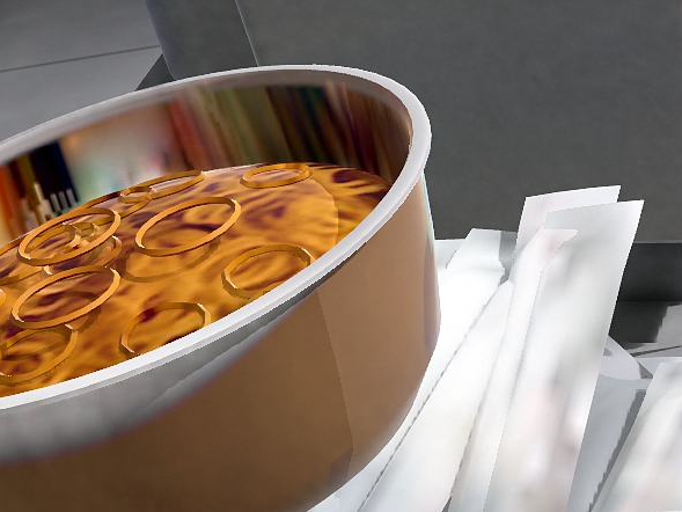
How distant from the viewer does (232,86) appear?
1.567ft

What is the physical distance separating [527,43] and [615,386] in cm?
24.4

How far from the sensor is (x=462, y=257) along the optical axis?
0.54 metres

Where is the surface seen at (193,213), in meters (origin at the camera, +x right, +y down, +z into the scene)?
(-0.029, -0.008, 0.447)

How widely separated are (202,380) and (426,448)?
0.10 meters

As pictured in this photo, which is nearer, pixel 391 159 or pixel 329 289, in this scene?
pixel 329 289

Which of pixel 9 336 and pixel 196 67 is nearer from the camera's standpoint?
pixel 9 336

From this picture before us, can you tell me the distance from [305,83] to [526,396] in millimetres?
78

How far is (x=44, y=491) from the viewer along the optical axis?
1.265 feet

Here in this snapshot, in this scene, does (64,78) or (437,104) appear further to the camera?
(64,78)

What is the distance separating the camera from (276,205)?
0.44 m

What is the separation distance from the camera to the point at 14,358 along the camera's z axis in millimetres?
415

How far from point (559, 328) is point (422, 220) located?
75mm

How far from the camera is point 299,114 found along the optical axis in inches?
18.55

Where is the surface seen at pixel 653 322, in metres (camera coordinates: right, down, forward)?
(0.110, 0.023, 0.804)

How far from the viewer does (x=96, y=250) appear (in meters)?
0.44

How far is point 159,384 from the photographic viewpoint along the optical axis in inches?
14.78

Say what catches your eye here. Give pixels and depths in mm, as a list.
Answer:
- orange rubber band (65, 273): 428 mm
